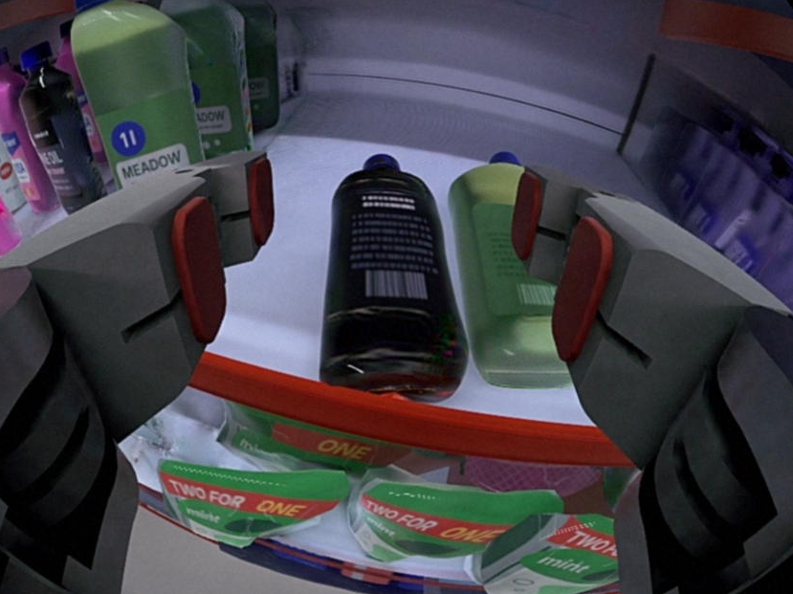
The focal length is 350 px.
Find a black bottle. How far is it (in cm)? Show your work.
Pixel: (378, 232)
Edge pixels: (326, 277), (453, 288)
Size in the image = sqrt((453 - 326)^2 + (288 - 277)^2) = 127 px
True size: about 6.5 cm
Depth = focal length * true size / size in the image = 350 * 6.5 / 127 = 17.9 cm
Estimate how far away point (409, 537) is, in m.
0.27
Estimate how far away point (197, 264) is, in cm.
6.4
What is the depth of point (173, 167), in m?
0.22
